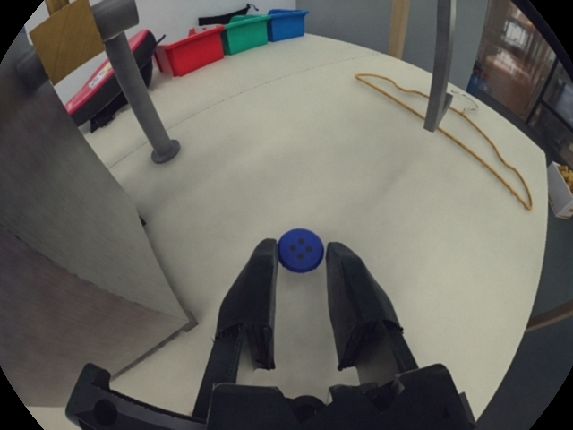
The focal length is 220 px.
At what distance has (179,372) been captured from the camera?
0.325 feet

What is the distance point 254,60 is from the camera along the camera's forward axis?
34.4 cm

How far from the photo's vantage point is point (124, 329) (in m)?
0.067

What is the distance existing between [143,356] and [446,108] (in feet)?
0.711

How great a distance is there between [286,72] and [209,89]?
0.121 m

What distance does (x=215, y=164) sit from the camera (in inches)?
7.41

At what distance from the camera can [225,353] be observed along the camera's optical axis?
0.156 ft

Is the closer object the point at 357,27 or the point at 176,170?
the point at 176,170

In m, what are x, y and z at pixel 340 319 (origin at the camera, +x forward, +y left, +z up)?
(0.065, -0.018, -0.034)

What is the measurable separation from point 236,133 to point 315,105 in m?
0.097

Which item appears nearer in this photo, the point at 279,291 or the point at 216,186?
the point at 279,291

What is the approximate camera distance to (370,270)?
0.130m

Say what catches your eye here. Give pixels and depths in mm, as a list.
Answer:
- grey strip (437,101): 64 mm
- blue disc (296,243): 101 mm
- green bin (233,35): 346 mm
- red bin (175,62): 310 mm
- blue bin (291,26): 411 mm

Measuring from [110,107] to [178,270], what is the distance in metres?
0.374

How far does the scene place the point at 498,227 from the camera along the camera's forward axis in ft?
0.445

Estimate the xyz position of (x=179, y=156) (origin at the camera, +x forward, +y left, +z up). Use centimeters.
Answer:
(20.0, 10.7, 5.8)

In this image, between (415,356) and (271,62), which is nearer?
(415,356)

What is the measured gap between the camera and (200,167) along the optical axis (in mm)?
187
